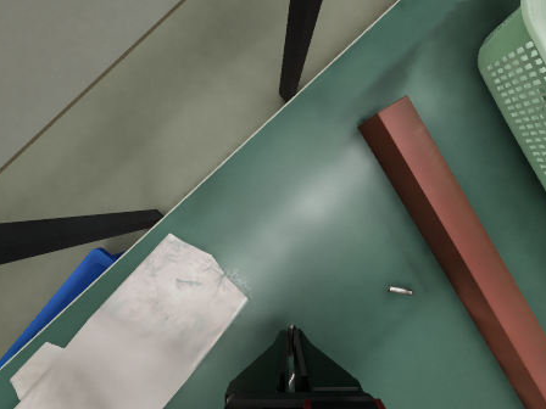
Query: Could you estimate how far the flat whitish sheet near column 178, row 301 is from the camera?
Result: About 21.9 cm from the camera.
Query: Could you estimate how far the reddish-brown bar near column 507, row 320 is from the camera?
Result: About 19.3 cm from the camera.
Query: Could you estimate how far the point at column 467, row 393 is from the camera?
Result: About 22.9 cm from the camera.
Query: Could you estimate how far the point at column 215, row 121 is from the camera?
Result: About 94.6 cm from the camera.
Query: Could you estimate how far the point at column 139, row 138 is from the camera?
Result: About 94.2 cm from the camera.
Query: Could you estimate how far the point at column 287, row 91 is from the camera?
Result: About 85.1 cm from the camera.
